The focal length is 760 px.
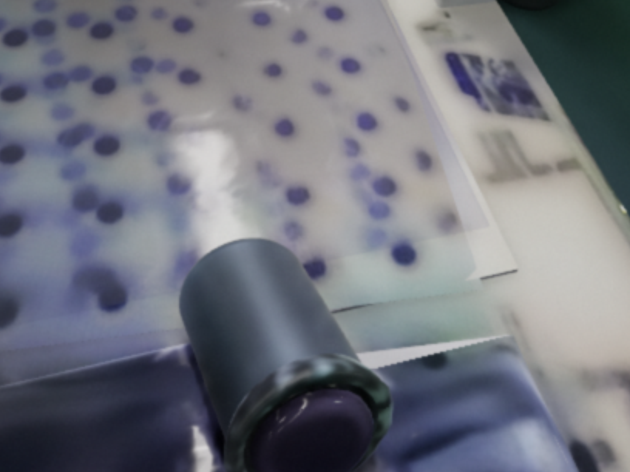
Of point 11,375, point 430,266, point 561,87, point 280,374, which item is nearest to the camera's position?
point 280,374

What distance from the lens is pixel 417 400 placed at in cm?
34.7

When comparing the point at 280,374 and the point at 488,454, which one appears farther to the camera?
the point at 488,454

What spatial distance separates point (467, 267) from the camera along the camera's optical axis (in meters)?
0.401

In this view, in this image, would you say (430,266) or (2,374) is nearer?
(2,374)

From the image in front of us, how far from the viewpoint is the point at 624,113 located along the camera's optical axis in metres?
0.506

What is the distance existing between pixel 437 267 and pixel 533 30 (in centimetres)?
24.5

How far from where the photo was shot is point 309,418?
0.897ft

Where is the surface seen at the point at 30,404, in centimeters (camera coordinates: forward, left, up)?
(34.2, 12.3, -7.3)

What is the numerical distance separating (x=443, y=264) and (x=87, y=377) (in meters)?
0.184

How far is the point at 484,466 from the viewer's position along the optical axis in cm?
31.9

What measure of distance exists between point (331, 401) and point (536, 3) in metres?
0.395

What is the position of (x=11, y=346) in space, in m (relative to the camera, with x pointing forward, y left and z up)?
(0.362, 0.138, -0.050)

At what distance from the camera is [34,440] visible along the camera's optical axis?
32.6cm

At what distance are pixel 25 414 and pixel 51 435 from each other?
19 millimetres

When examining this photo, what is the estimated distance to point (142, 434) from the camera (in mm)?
325

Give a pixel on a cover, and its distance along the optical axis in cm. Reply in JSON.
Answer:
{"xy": [326, 418], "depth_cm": 27.7}

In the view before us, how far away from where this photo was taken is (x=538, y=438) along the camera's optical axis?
32.7cm
